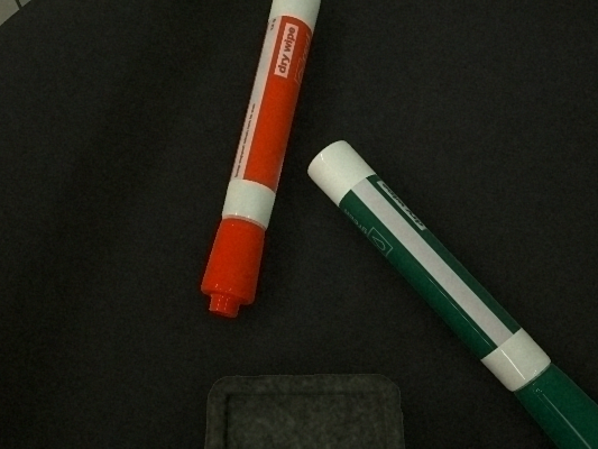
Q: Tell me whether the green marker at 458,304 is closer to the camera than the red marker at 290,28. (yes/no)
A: Yes
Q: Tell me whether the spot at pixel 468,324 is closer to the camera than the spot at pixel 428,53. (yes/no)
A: Yes
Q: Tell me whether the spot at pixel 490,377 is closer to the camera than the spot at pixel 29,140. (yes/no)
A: Yes
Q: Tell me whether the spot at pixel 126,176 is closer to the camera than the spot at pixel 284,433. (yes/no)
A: No
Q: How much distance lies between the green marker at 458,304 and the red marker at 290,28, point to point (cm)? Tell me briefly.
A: The distance from the green marker at 458,304 to the red marker at 290,28 is 10.9cm.
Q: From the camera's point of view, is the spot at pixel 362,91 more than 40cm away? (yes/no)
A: No
